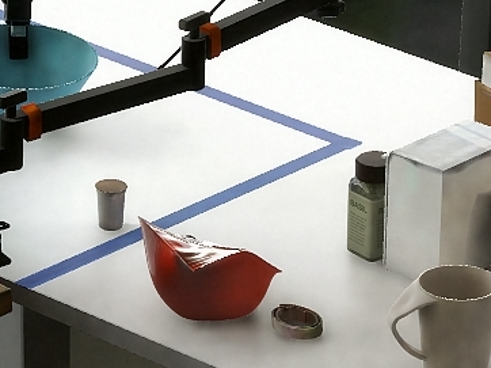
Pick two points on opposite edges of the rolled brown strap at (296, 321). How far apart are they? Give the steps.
Real size ≈ 5.2 cm
Endpoints: (272, 321), (322, 321)
Size in pixels = 322 - 272 = 50 px
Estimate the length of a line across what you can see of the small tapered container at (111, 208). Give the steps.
Real size ≈ 5.4 cm
Endpoints: (111, 179), (111, 230)
Size in pixels = 230 - 179 = 51 px
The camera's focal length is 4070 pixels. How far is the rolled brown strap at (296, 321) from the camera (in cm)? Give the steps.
Distance from the camera = focal length · real size / size in pixels = 4070 · 5.2 / 50 = 423.3 cm
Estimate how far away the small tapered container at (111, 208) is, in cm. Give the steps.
Distance from the camera = focal length · real size / size in pixels = 4070 · 5.4 / 51 = 430.9 cm
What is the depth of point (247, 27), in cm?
410.9
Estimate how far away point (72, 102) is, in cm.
395.6
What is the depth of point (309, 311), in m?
4.126
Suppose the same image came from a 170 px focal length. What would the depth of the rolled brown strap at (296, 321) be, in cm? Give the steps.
Distance from the camera = focal length · real size / size in pixels = 170 · 5.2 / 50 = 17.7 cm
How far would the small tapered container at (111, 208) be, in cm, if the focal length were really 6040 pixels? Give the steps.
Distance from the camera = focal length · real size / size in pixels = 6040 · 5.4 / 51 = 639.5 cm
